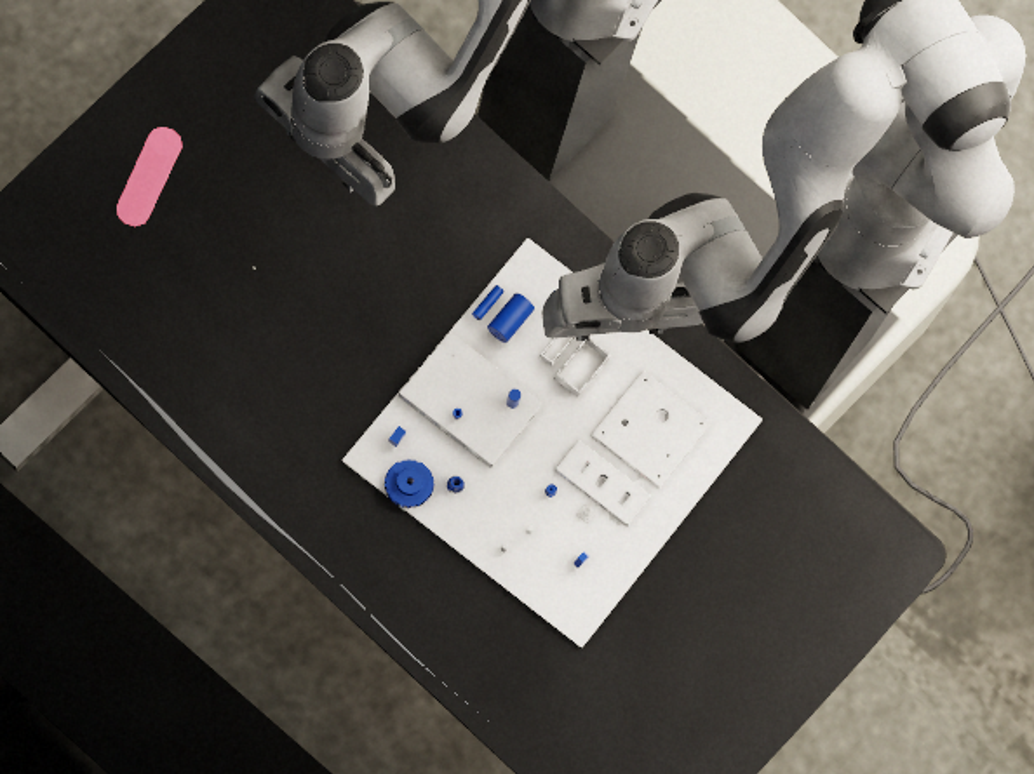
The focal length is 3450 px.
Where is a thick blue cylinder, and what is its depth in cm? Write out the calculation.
Location: (505, 329)
Endpoints: (494, 337), (527, 298)
Size in pixels = sqrt((527 - 494)**2 + (337 - 298)**2) = 51 px
True size ~ 6.5 cm
Depth = focal length * true size / size in pixels = 3450 * 6.5 / 51 = 439.7 cm
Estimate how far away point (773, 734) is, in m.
4.336
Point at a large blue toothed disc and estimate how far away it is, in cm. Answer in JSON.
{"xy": [401, 480], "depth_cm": 432.9}
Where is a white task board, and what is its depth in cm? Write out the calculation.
Location: (678, 435)
Endpoints: (435, 349), (671, 533)
Size in pixels = sqrt((671 - 435)**2 + (533 - 349)**2) = 299 px
True size ~ 38.1 cm
Depth = focal length * true size / size in pixels = 3450 * 38.1 / 299 = 439.6 cm
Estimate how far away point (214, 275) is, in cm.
439.4
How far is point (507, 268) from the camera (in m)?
4.443
